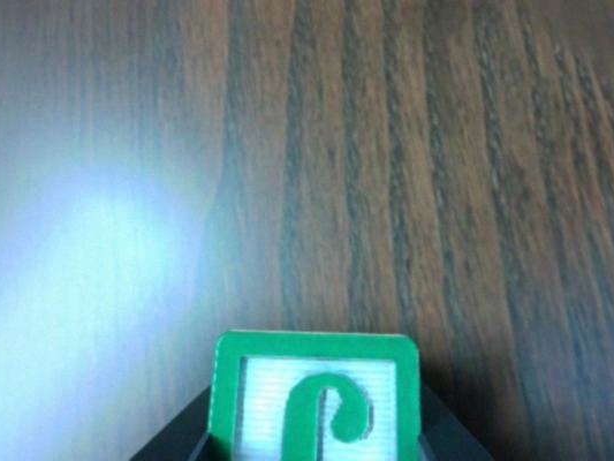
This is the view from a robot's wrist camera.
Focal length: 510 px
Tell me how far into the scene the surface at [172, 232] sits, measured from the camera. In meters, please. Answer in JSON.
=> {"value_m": 0.116}
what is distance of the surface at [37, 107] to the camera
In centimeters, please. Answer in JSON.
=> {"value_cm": 12.9}
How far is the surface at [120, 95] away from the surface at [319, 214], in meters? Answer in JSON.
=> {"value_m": 0.059}
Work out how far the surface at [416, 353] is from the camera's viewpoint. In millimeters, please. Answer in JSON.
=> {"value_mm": 74}
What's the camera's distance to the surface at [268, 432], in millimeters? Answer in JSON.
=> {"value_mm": 73}
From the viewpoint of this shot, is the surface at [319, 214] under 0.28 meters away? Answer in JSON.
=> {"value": true}
